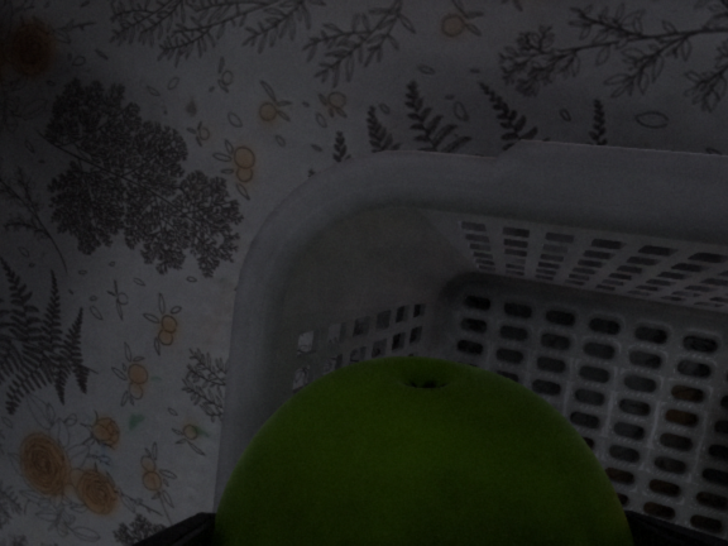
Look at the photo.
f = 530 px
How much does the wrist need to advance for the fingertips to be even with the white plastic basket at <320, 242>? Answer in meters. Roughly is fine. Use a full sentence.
Along where the gripper points, the separation between its tips and the white plastic basket at <320, 242> is 0.05 meters.
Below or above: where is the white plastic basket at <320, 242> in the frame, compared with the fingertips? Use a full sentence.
The white plastic basket at <320, 242> appears above the fingertips in the frame.
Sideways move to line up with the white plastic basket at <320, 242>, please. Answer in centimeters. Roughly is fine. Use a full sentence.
Taken left-right from the claw, the white plastic basket at <320, 242> is located 2 centimeters left.
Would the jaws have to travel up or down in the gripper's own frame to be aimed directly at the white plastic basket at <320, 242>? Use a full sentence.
For pointing at the white plastic basket at <320, 242>, the required vertical shift in the gripper's own frame is up.
